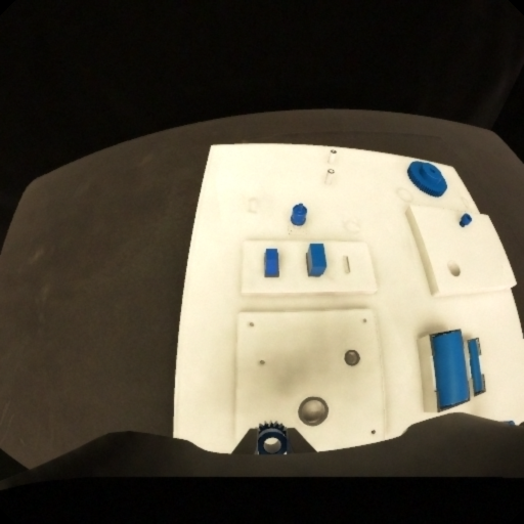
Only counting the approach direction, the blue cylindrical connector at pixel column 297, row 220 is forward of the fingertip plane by 4.7 inches.
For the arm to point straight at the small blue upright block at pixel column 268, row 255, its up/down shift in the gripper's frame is 3.5 inches up.
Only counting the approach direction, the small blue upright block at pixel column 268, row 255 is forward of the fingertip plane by 3.6 inches.
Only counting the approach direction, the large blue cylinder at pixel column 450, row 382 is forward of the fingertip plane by 1.2 inches.
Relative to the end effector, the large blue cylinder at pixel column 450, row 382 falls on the right.
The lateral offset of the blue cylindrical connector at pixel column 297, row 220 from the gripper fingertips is 1.1 inches to the right.
